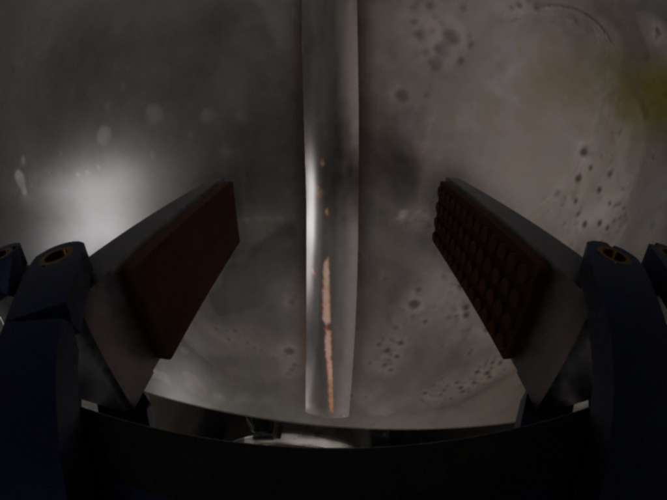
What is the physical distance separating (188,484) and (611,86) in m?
0.167

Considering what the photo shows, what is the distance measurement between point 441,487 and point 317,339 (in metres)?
0.104

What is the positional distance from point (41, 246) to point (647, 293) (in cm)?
21.1

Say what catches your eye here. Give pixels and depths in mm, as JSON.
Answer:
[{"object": "metal ladle", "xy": [339, 245], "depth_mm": 100}]

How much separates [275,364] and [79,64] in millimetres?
161

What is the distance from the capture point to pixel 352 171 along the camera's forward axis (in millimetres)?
91

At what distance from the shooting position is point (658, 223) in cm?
11.2

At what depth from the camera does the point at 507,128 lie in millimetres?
97

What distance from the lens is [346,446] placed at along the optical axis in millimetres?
368

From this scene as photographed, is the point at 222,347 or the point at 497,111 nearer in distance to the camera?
the point at 497,111

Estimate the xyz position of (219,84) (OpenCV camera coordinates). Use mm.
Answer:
(-38, -55, 91)

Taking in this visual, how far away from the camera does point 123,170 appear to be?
0.337 feet

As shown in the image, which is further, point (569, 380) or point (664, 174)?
point (664, 174)

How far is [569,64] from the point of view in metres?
0.083

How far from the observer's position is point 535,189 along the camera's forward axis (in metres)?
0.107

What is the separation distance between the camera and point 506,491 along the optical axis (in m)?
0.014

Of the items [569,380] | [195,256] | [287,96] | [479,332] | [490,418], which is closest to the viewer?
[569,380]

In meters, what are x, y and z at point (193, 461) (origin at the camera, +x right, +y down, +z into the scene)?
(-0.009, 0.014, 0.016)
